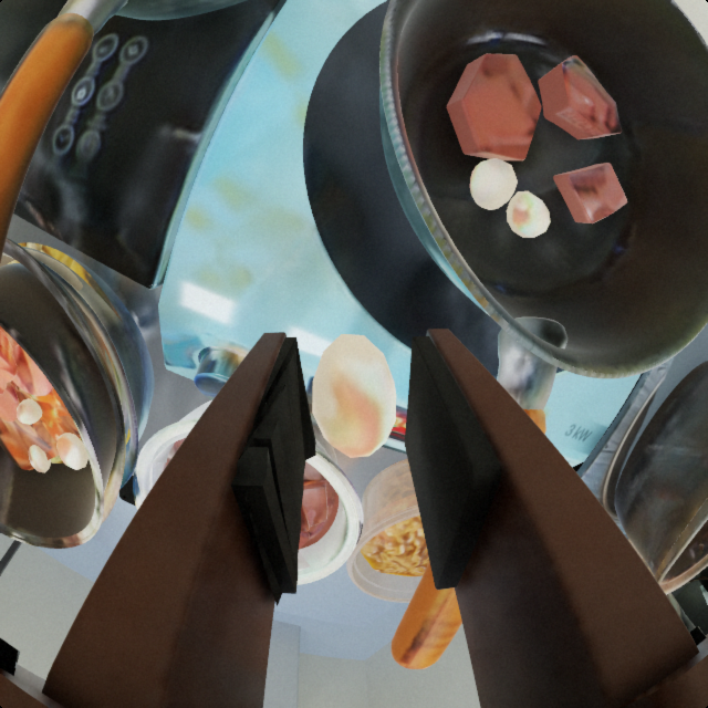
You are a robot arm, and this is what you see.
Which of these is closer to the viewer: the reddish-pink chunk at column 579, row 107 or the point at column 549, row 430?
the reddish-pink chunk at column 579, row 107

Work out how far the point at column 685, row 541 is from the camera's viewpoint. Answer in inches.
approximately 5.5 in

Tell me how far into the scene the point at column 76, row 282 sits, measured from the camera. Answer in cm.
approximately 16.7 cm

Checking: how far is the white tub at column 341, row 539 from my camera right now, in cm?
approximately 23.4 cm

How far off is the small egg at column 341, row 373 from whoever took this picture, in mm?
approximately 68 mm

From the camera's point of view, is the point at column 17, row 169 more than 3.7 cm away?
yes

